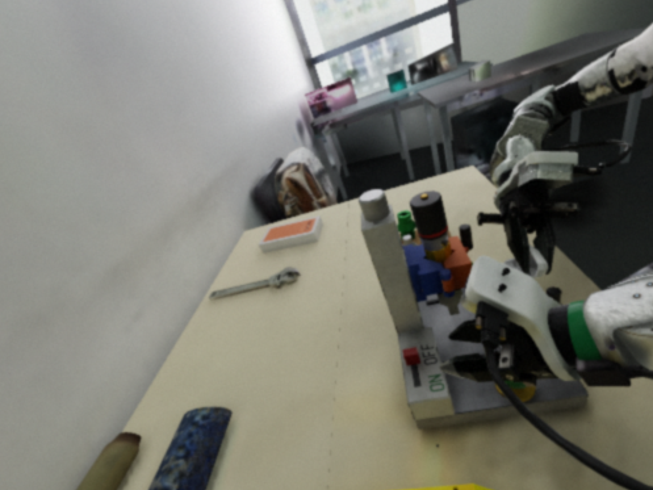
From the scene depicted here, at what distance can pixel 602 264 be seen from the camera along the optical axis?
1.256m

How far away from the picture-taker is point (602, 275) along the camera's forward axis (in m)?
1.213

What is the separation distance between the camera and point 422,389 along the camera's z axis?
1.066 ft

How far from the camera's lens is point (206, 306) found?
0.771m

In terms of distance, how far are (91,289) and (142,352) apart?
0.155m

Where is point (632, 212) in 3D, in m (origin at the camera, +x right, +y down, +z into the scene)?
(1.643, -0.176, 1.440)

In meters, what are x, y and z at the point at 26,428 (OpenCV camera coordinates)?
(-0.402, 0.251, 0.437)

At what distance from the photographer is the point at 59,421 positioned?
0.472 meters

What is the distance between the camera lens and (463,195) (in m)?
0.764

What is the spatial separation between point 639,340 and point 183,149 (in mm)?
1036

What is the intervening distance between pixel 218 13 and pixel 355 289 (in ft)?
5.038

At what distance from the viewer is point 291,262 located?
0.803 metres

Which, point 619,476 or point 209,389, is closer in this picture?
point 619,476

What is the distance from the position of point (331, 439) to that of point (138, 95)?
91.1cm

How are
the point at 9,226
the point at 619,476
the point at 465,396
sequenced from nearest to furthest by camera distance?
1. the point at 619,476
2. the point at 465,396
3. the point at 9,226

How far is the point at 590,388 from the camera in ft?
1.019
